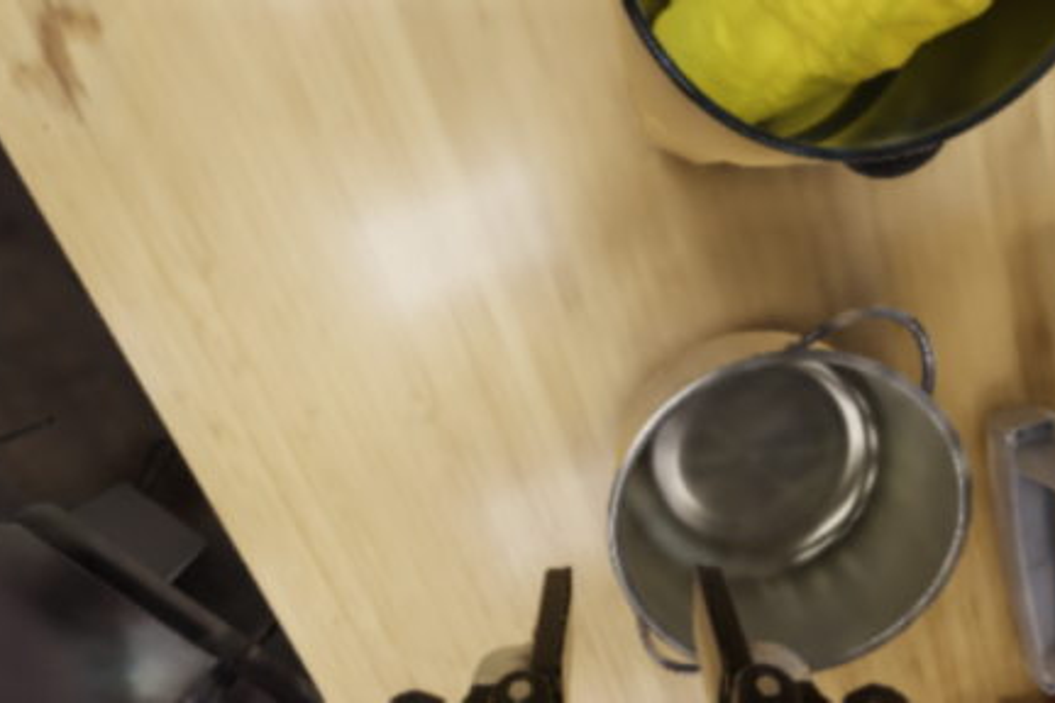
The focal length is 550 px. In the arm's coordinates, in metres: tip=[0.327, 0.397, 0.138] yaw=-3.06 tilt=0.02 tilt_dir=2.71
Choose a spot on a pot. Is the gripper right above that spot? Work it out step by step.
Pot: at (863, 474)
Going straight down, the gripper lands at: (621, 466)
Offset right in the picture ≈ 0.104 m
Offset up in the picture ≈ -0.005 m
Picture right, in the arm's axes = (cos(yaw), sin(yaw)) = (cos(-3.06), sin(-3.06)) = (-0.997, -0.082)
Picture up, in the arm's axes = (-sin(yaw), cos(yaw)) = (0.082, -0.997)
Move = offset right × picture right + offset up × picture up = 0.104 × (-0.997, -0.082) + (-0.005) × (0.082, -0.997) = (-0.104, -0.004) m
New position = tip + move = (0.327, 0.397) + (-0.104, -0.004) = (0.223, 0.393) m
Distance to move = √((-0.104)² + (-0.004)²) = 0.104 m
Lined up (within 0.02 m)? 0.104 ≥ 0.02, so no
